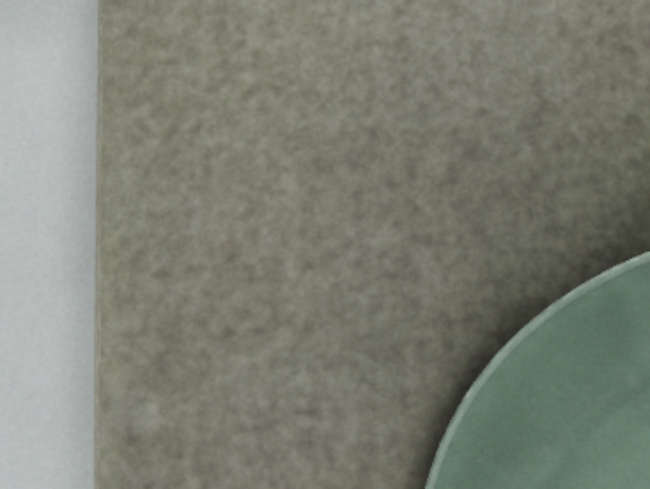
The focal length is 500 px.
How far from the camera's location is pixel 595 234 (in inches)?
5.72

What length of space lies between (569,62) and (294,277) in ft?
0.334

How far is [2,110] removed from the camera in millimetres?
195

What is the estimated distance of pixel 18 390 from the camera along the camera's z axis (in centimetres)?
18.0

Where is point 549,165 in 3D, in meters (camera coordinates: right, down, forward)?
(0.064, -0.022, 0.147)

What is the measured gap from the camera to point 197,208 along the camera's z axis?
0.142m

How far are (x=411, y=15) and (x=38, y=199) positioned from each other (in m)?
0.153

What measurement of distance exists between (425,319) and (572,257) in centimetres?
4.5

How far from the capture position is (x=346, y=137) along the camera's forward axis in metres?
0.145

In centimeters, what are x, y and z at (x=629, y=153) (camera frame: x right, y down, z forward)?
(8.7, -2.6, 14.9)

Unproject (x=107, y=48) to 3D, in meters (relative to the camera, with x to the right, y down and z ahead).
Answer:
(-0.067, -0.060, 0.151)

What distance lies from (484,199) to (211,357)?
8.9cm

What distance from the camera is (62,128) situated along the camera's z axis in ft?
0.640

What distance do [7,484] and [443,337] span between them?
168 millimetres

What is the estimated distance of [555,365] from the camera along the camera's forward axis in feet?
0.423

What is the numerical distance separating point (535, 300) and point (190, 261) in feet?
0.321

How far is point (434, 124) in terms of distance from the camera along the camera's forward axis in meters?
0.147

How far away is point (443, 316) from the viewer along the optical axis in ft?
0.459
